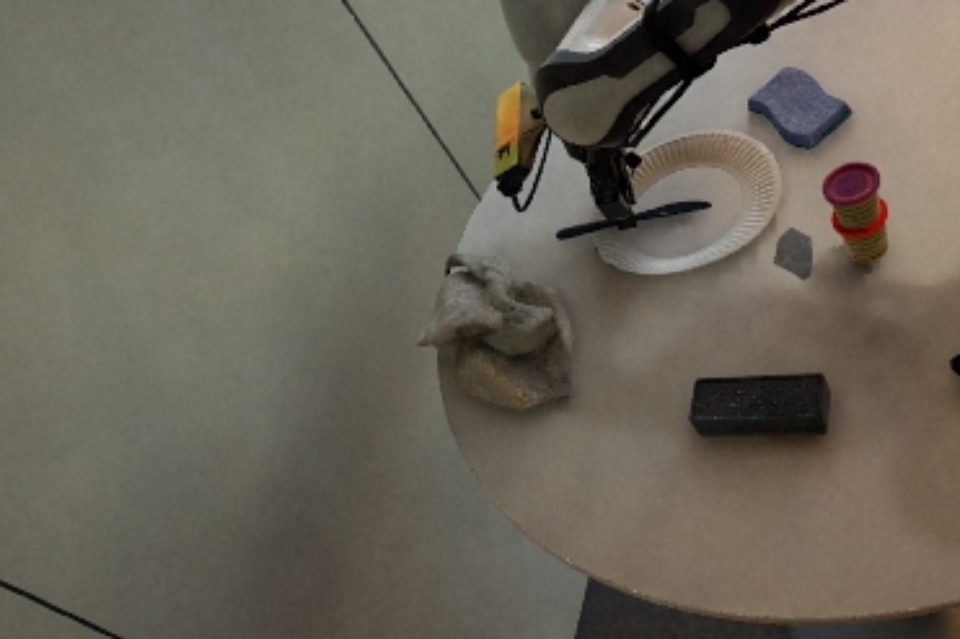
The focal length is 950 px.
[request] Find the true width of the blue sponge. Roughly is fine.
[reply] 3 inches or so.
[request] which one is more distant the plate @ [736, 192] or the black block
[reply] The farther one is the plate.
